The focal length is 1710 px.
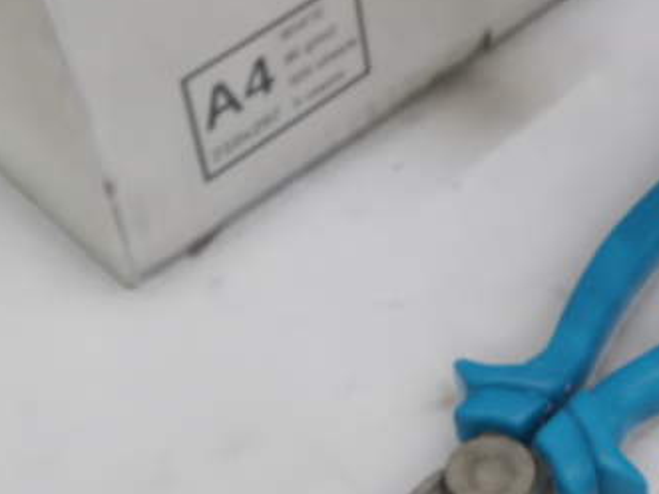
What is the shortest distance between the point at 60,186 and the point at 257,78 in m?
0.052

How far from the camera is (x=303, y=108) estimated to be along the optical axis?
0.410 meters

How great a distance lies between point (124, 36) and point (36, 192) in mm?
72

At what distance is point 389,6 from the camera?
411 mm

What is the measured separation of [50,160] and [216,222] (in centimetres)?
4.2

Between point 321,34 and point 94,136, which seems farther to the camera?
point 321,34

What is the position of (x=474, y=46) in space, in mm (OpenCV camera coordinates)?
(37, -52, 440)

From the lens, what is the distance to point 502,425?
34.7 centimetres

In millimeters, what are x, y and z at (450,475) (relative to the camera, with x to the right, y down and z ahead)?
(24, 45, 341)

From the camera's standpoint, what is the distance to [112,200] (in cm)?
38.6

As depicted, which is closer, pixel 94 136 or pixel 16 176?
pixel 94 136

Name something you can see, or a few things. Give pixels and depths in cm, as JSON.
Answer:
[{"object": "blue handled pliers", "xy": [526, 435], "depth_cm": 34.9}]

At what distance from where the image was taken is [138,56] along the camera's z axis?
36.9 centimetres

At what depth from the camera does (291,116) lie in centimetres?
40.9

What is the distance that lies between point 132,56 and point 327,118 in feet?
0.215

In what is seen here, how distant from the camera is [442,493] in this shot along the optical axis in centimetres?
34.3

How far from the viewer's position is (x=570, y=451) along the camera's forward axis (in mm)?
338
